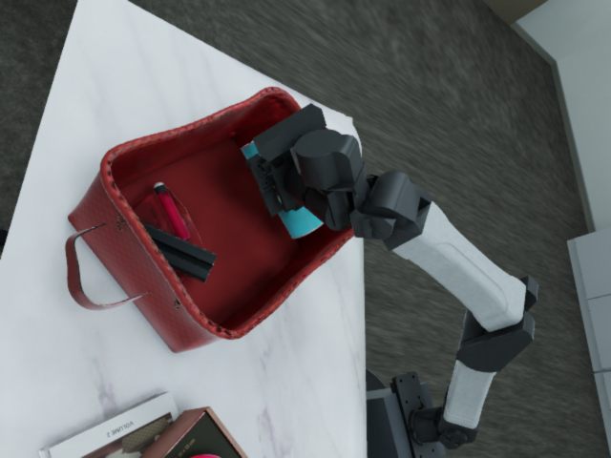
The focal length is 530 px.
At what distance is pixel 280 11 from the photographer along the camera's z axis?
2.41 metres

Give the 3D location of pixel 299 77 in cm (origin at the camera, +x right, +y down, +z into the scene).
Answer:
(-2.7, -66.6, 234.0)

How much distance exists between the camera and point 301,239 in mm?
964

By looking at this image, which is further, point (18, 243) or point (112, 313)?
point (112, 313)

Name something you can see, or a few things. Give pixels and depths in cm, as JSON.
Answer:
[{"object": "pink stick", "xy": [160, 187], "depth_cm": 74.3}]

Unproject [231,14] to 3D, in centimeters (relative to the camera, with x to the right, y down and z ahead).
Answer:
(-30.4, -88.0, 218.3)

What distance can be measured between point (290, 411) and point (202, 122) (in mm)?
467

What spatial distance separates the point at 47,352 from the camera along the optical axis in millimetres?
643

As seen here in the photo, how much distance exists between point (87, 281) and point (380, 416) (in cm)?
59.3

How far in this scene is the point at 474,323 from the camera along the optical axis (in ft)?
2.41

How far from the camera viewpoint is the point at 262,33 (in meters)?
2.27

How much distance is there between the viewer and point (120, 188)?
0.77 m

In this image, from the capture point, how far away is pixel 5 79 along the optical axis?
4.843ft

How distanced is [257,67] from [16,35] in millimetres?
910

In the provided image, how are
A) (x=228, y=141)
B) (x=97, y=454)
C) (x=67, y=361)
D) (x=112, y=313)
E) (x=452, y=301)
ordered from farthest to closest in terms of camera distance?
1. (x=452, y=301)
2. (x=228, y=141)
3. (x=112, y=313)
4. (x=67, y=361)
5. (x=97, y=454)

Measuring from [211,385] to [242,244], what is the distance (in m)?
0.23

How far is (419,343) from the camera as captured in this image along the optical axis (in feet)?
7.49

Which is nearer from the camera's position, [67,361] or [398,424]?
[67,361]
